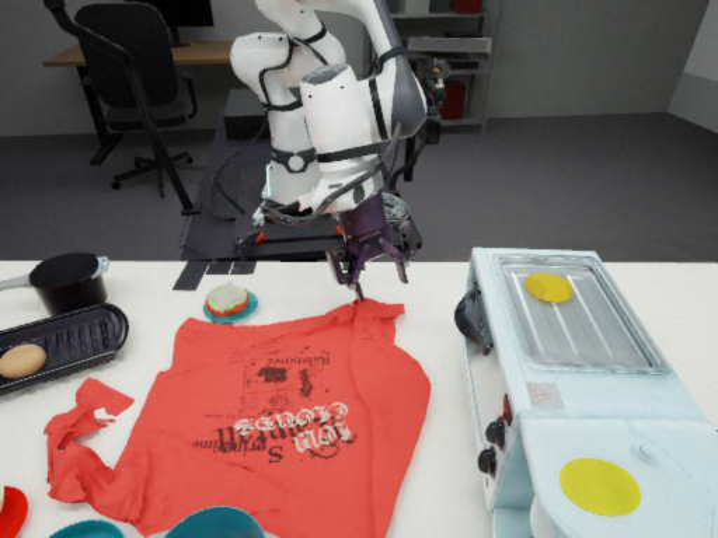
Operator: Can you tell how far the black pot at x=55, y=275 is from the camera? Measure in inches.
Robot: 35.5 inches
Operator: How far do you reckon the teal plate at x=243, y=311 is from the spot at x=27, y=346? Measure in inches.
Robot: 13.8 inches
Operator: Where along the depth axis is the grey griddle tray at x=596, y=331, counting from the camera? Measure in inches.
Robot: 22.1 inches
Operator: please estimate depth for the red shirt at x=232, y=422
Measure in inches.
Robot: 26.7 inches
